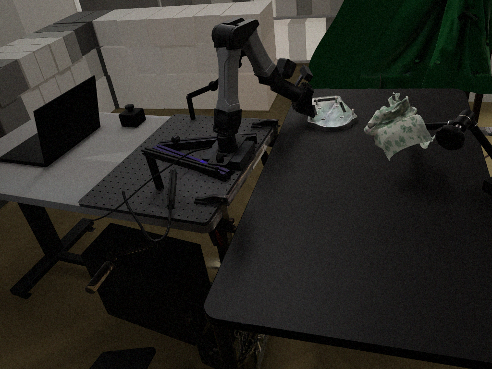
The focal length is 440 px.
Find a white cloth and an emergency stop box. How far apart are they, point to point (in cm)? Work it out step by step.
White cloth: at (395, 123), depth ≈ 122.6 cm
Emergency stop box: at (129, 121), depth ≈ 184.3 cm
Difference across the image ≈ 91.9 cm
Depth difference = 184.3 - 122.6 = 61.7 cm
Straight-line distance = sqrt(difference across the image^2 + depth difference^2) = sqrt(91.9^2 + 61.7^2) = 110.7 cm
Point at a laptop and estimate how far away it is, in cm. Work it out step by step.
Pixel: (83, 116)
Opposite edges: (8, 162), (97, 96)
Span in the image = sqrt((97 - 8)^2 + (162 - 96)^2) = 111 px
Physical span ≈ 43.0 cm
Distance = focal length * physical span / span in the image = 440 * 43.0 / 111 = 170.5 cm
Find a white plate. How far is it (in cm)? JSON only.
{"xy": [325, 121], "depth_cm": 165.7}
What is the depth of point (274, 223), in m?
1.232
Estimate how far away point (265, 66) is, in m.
1.468
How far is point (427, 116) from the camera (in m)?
1.638
